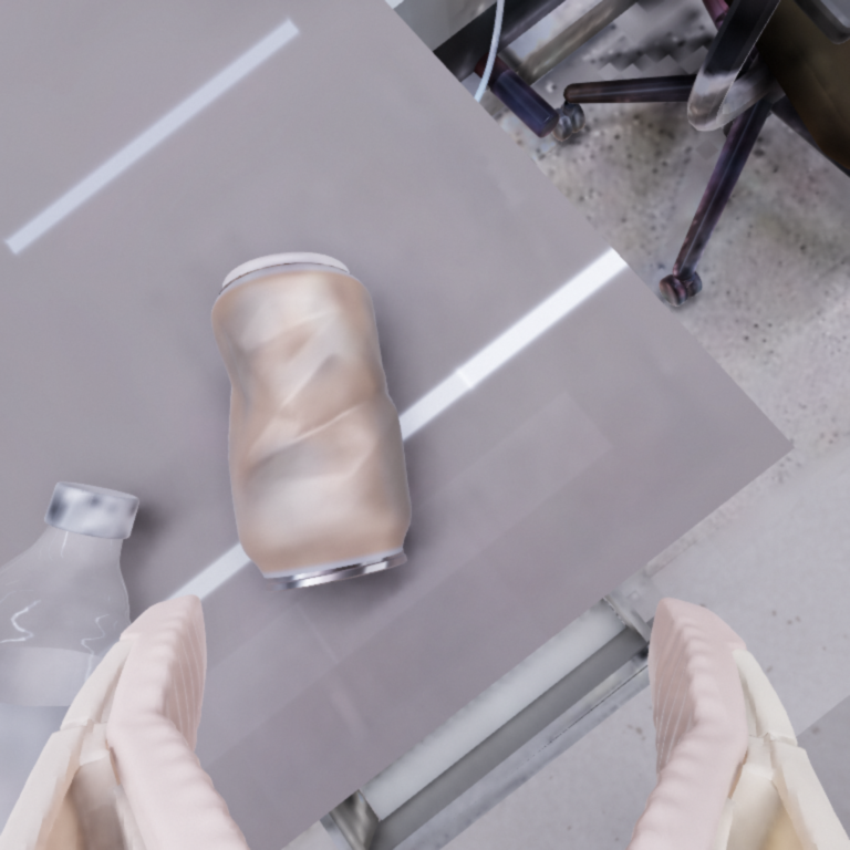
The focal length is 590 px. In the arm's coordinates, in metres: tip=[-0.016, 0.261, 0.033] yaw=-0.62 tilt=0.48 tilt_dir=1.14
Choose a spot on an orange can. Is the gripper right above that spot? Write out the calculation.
Orange can: at (334, 477)
Spot straight below the gripper: (451, 569)
Offset right in the picture ≈ -0.035 m
Offset up in the picture ≈ 0.037 m
Picture right, in the arm's axes = (cos(yaw), sin(yaw)) = (cos(-0.62), sin(-0.62)) = (0.814, -0.581)
Picture up, in the arm's axes = (-sin(yaw), cos(yaw)) = (0.581, 0.814)
Move = offset right * picture right + offset up * picture up = -0.035 * (0.814, -0.581) + 0.037 * (0.581, 0.814) = (-0.007, 0.050) m
New position = tip + move = (-0.016, 0.261) + (-0.007, 0.050) = (-0.023, 0.311) m
Length of the move = sqrt((-0.007)^2 + 0.050^2) = 0.050 m
Lined up (within 0.02 m)? 0.050 >= 0.02, so no
